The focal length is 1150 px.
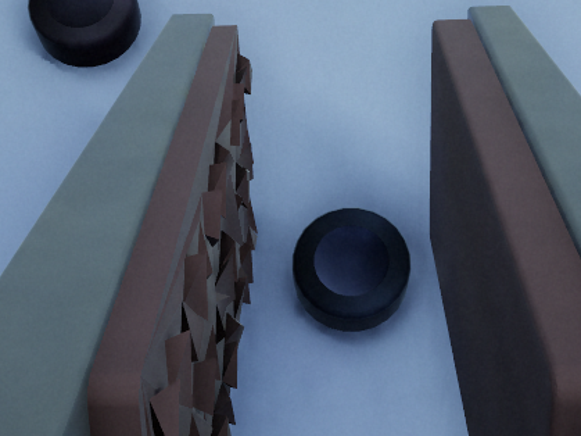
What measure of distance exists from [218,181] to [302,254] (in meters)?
0.038

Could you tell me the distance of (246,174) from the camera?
8.5 centimetres

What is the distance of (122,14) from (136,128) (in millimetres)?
50

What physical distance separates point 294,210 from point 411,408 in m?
0.022

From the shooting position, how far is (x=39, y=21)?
11.5 centimetres

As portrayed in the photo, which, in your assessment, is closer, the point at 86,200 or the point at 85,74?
the point at 86,200

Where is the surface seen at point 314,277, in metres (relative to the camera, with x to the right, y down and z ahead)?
(0.002, 0.005, 0.104)

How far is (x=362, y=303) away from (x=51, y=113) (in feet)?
0.125

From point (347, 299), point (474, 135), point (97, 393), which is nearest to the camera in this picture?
point (97, 393)

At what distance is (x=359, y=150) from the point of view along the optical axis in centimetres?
11.4

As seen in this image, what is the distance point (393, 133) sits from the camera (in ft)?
0.376

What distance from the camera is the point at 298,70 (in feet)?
0.386

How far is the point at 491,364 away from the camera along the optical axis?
60 millimetres

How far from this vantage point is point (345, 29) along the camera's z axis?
0.119 metres

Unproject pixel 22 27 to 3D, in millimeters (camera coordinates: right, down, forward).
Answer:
(-28, -20, 121)

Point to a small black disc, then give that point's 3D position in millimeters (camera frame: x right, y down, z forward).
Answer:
[339,260], at (4, 4, 105)

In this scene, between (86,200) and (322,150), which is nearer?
(86,200)

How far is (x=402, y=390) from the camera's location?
0.345ft
